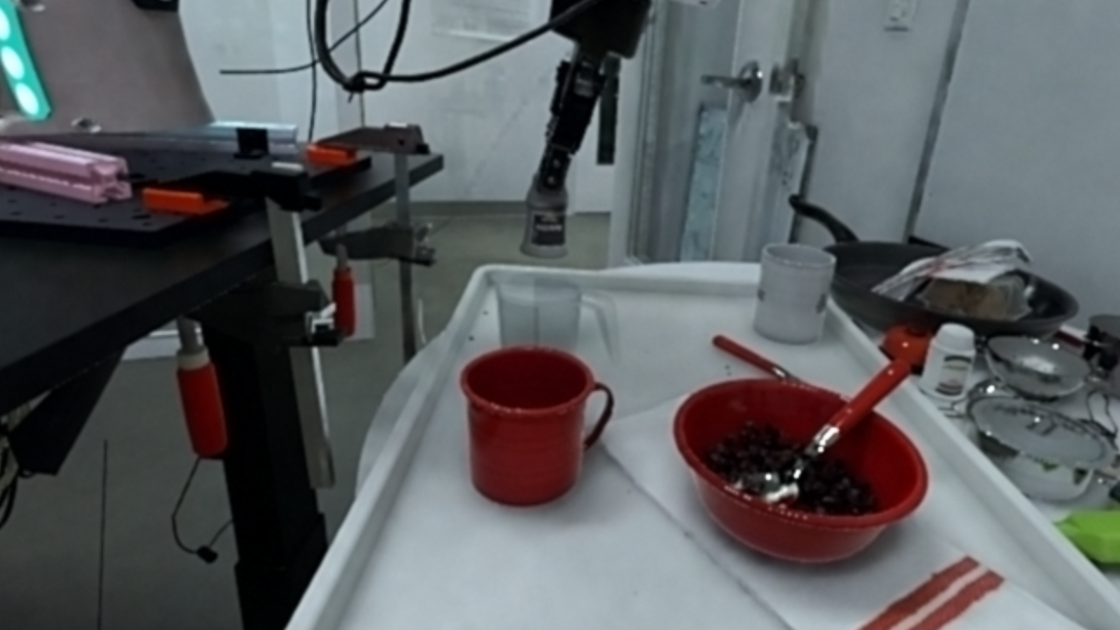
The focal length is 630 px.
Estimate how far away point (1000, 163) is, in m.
1.078
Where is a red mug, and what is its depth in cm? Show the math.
Location: (531, 383)
Opposite edges: (531, 345), (548, 502)
Size in pixels = sqrt((548 - 531)^2 + (502 - 345)^2) = 158 px
Physical size ≈ 11.2 cm
Depth = focal length * physical size / size in pixels = 630 * 11.2 / 158 = 44.7 cm
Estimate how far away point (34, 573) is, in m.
1.205
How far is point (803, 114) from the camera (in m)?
1.561
